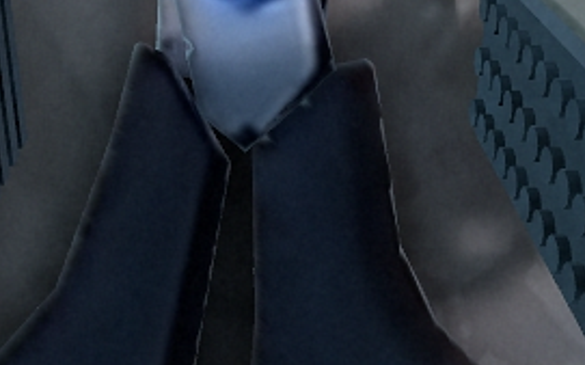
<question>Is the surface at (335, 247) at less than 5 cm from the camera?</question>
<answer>no</answer>
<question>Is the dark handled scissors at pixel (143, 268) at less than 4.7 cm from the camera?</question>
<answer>no</answer>
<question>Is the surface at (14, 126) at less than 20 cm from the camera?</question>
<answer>yes</answer>
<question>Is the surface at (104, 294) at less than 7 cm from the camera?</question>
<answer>no</answer>
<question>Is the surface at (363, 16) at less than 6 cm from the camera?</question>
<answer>no</answer>
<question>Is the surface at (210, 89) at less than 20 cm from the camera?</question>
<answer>yes</answer>
